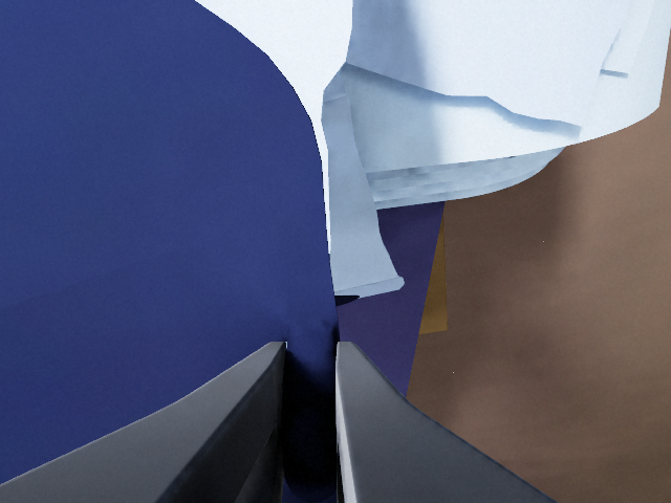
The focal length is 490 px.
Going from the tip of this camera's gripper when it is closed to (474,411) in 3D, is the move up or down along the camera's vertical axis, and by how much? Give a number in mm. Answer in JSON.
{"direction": "down", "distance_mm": 503}

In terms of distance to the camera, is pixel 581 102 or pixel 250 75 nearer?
pixel 250 75

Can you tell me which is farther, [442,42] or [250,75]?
[442,42]

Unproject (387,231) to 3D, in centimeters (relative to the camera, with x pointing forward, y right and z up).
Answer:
(35.7, 3.8, 1.5)

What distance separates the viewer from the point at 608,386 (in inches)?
61.14

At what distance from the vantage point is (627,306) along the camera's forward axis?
137.0 centimetres

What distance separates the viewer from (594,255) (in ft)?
4.156

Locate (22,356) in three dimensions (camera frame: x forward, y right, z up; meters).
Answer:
(0.109, -0.069, -0.023)

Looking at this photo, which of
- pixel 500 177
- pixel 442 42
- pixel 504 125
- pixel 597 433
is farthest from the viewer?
pixel 597 433

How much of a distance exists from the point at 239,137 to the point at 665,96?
4.093 feet

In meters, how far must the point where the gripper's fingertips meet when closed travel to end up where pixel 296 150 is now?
0.039

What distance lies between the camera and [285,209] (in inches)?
3.36

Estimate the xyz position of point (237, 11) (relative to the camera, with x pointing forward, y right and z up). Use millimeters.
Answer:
(84, -17, 41)

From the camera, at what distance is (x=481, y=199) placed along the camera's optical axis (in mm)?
1161

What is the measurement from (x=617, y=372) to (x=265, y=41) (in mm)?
1746

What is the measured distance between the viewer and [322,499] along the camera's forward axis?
0.081 m

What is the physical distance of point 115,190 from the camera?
0.308 ft

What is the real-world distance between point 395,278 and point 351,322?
139 millimetres

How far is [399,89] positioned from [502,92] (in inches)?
1.52

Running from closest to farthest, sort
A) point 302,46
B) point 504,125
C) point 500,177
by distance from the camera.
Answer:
point 302,46, point 504,125, point 500,177

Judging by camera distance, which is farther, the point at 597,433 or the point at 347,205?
the point at 597,433

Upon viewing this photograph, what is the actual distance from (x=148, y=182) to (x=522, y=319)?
142.0cm

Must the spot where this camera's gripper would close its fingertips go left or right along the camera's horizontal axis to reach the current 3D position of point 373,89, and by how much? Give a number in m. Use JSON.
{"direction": "right", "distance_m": 0.019}

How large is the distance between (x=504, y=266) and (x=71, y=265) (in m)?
1.276

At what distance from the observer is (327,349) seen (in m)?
0.077

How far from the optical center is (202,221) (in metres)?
0.089

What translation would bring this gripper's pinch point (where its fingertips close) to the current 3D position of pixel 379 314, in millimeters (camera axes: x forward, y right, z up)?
(303, 39, -29)
